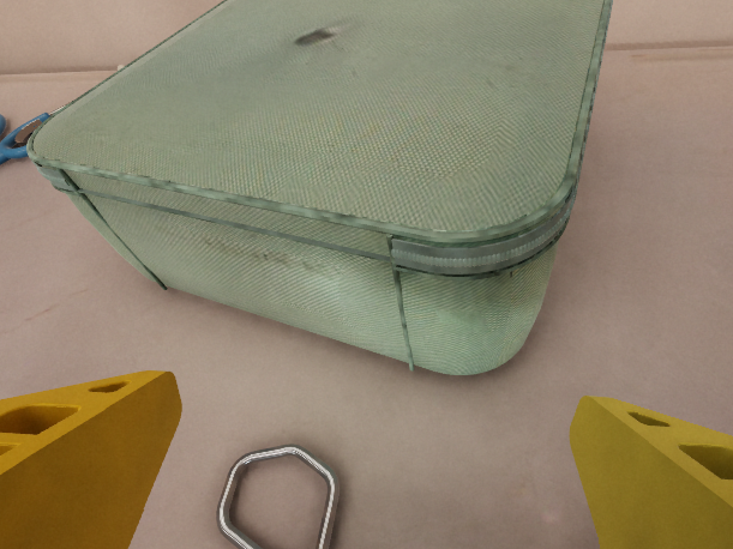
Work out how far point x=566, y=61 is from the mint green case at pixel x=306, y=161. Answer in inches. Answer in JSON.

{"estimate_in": 4.3}

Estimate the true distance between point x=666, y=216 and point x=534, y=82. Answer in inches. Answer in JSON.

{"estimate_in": 5.2}

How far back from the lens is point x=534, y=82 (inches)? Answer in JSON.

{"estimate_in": 5.9}

